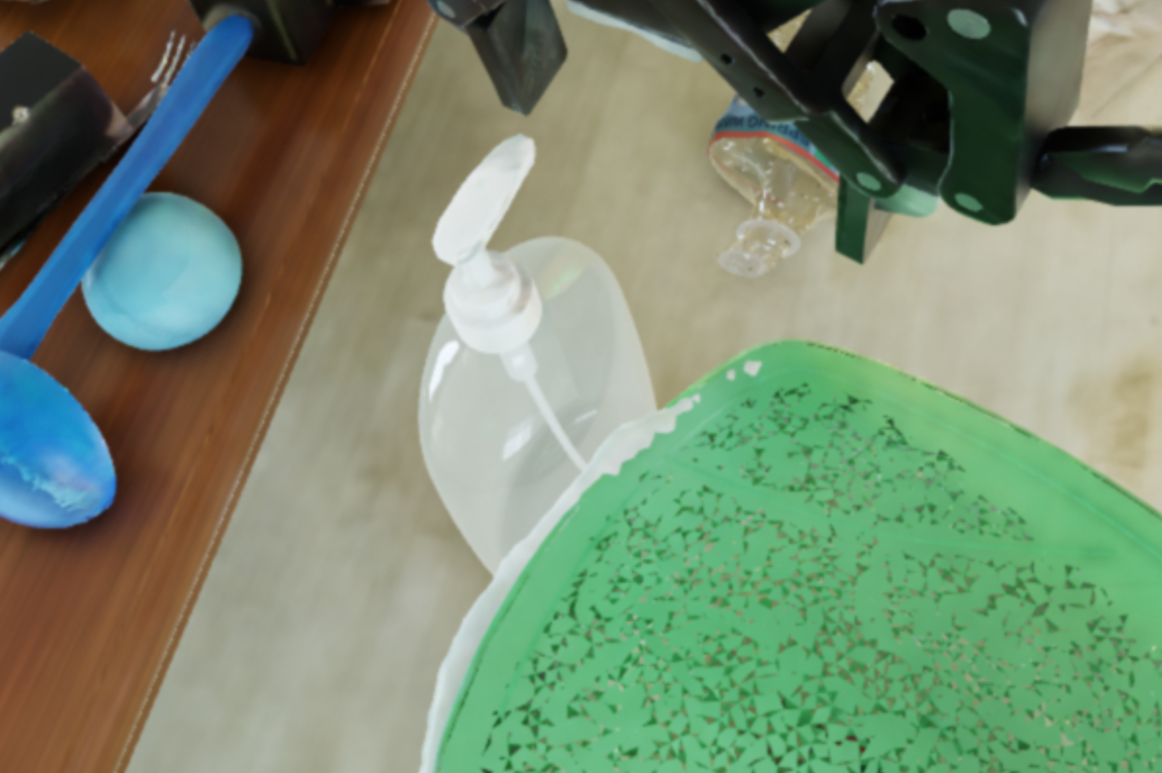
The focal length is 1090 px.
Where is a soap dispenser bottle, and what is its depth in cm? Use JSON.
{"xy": [513, 437], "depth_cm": 35.7}
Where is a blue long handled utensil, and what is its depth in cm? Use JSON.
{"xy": [63, 455], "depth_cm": 37.9}
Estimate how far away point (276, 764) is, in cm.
51.1
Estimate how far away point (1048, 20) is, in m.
0.151
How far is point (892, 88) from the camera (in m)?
0.206
